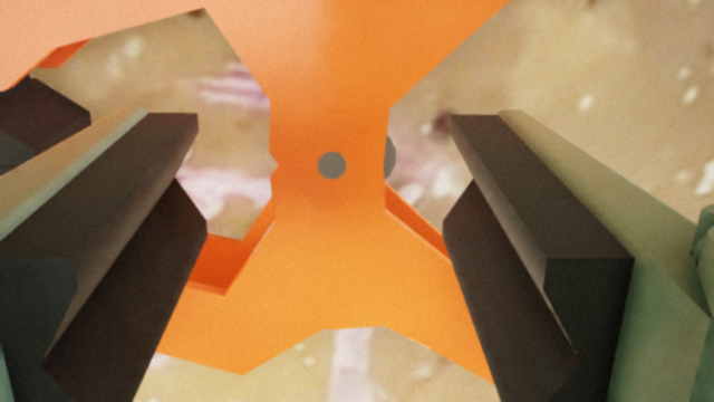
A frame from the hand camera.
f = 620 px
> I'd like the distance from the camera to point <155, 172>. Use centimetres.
7.5 centimetres
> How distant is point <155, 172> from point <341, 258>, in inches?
2.0 inches
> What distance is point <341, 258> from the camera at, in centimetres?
11.8 centimetres
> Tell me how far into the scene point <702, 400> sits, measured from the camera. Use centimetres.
4.4 centimetres
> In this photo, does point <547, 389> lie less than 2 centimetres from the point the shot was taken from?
nope
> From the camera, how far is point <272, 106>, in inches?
4.2 inches
